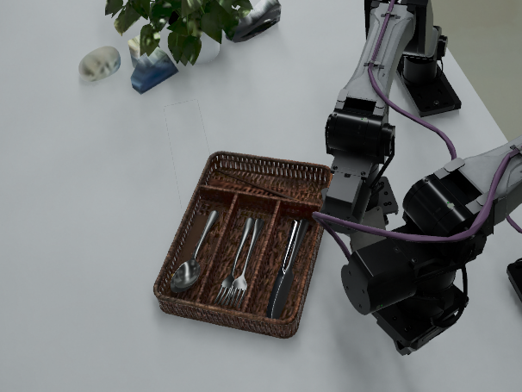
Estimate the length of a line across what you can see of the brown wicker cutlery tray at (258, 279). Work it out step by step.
Actual size ≈ 24.4 cm
Edge pixels: (180, 224), (316, 255)
Size in pixels = √((316 − 180)² + (255 − 224)²) = 139 px
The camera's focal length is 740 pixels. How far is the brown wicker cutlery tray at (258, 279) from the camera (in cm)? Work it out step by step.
Distance from the camera = focal length × actual size / size in pixels = 740 × 24.4 / 139 = 129.9 cm
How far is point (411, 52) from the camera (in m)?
1.14
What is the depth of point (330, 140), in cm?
97.7
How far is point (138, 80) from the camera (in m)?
1.63
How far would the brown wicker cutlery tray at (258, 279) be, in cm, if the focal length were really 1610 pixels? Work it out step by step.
Distance from the camera = focal length × actual size / size in pixels = 1610 × 24.4 / 139 = 282.6 cm
